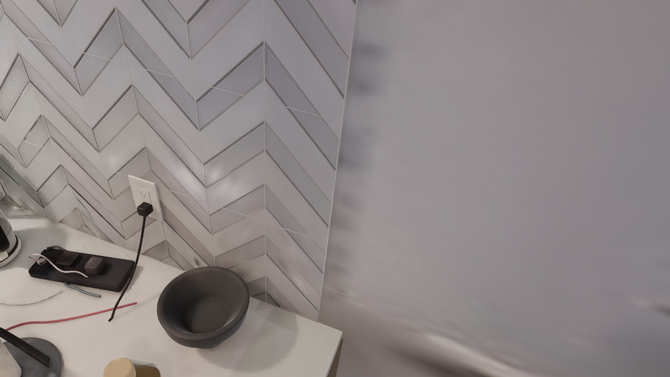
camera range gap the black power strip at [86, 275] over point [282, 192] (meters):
0.230
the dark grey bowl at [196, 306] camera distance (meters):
1.022
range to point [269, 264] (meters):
1.010
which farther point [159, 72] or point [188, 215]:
point [188, 215]
